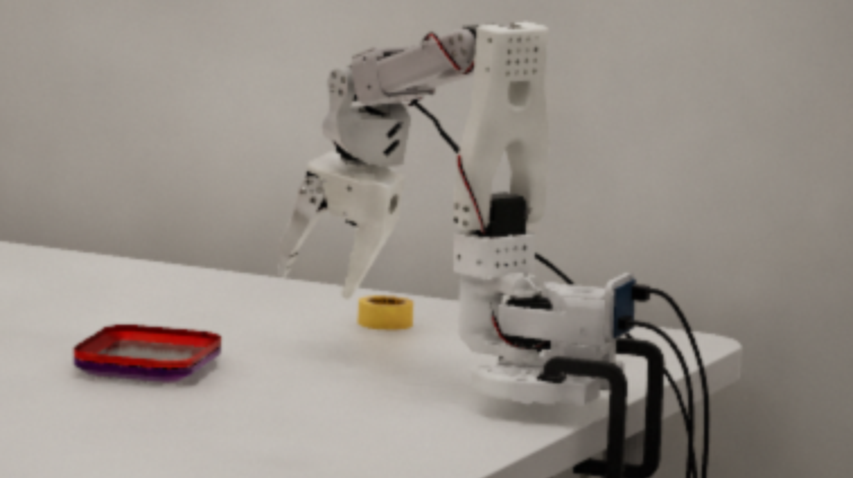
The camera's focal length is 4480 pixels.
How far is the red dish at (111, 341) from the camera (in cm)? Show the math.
True size ≈ 9.4 cm
Edges: (81, 340), (209, 352)
Size in the image = √((209 − 81)² + (352 − 340)²) = 129 px
Depth = focal length × true size ÷ size in the image = 4480 × 9.4 ÷ 129 = 326.4 cm
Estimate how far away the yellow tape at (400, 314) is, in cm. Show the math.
True size ≈ 4.2 cm
Edges: (356, 312), (412, 312)
Size in the image = 412 − 356 = 56 px
Depth = focal length × true size ÷ size in the image = 4480 × 4.2 ÷ 56 = 336.0 cm
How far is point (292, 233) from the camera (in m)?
3.266
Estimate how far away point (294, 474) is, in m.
2.885
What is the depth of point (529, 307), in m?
3.087
